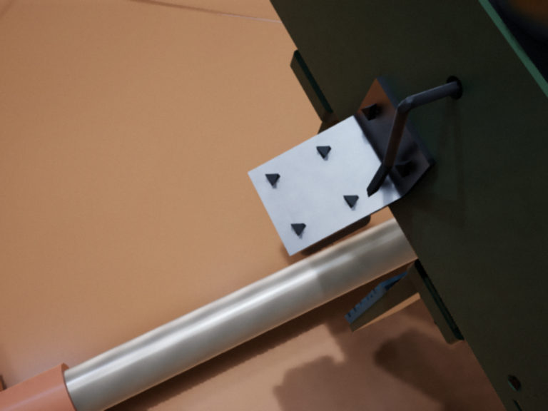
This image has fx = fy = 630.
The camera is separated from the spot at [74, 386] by 25cm.
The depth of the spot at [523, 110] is 12cm.
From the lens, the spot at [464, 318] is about 17cm away.
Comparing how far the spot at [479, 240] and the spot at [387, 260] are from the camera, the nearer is the spot at [479, 240].
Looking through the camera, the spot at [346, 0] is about 17cm away.
